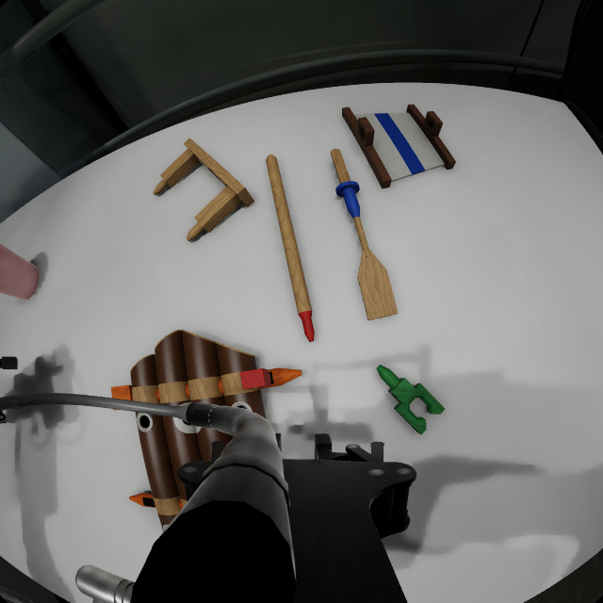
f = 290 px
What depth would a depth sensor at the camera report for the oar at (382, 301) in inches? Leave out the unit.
9.2
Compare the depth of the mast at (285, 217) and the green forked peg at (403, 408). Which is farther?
mast
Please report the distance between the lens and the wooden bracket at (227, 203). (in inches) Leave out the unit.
10.2
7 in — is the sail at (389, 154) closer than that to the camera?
no
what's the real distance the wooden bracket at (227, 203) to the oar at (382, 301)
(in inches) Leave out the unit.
6.6
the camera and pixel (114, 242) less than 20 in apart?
yes
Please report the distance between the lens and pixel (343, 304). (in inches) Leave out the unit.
9.5
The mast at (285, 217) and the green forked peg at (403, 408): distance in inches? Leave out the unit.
7.5
